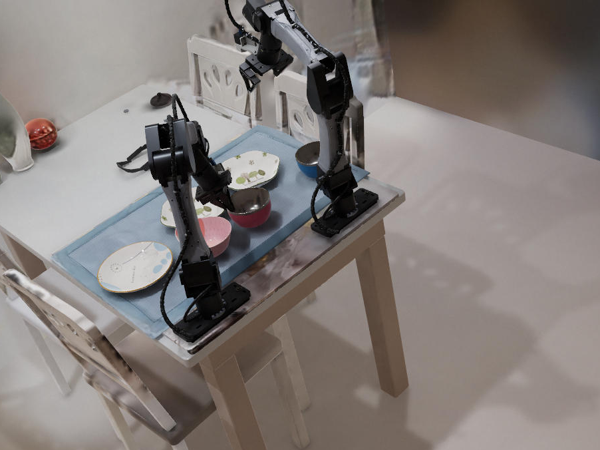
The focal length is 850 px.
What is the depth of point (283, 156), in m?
2.529
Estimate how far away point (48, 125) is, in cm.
281.2
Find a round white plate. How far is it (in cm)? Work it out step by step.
Position in the image: (142, 260)
Edge pixels: (97, 279), (172, 254)
Size in the image = √((172 - 97)² + (279 - 254)²) = 79 px
True size ≈ 20.0 cm
Distance from the camera = focal length × true size / size in the image = 850 × 20.0 / 79 = 215.2 cm
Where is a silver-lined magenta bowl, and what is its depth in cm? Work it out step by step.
Position in the image: (247, 201)
Edge pixels: (228, 214), (270, 200)
Size in the image = √((270 - 228)² + (214 - 200)²) = 44 px
True size ≈ 11.5 cm
Distance from the camera = focal length × true size / size in the image = 850 × 11.5 / 44 = 222.2 cm
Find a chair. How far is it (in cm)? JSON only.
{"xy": [177, 406], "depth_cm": 221.8}
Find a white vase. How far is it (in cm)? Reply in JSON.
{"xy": [16, 148], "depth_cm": 268.3}
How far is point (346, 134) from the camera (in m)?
2.493
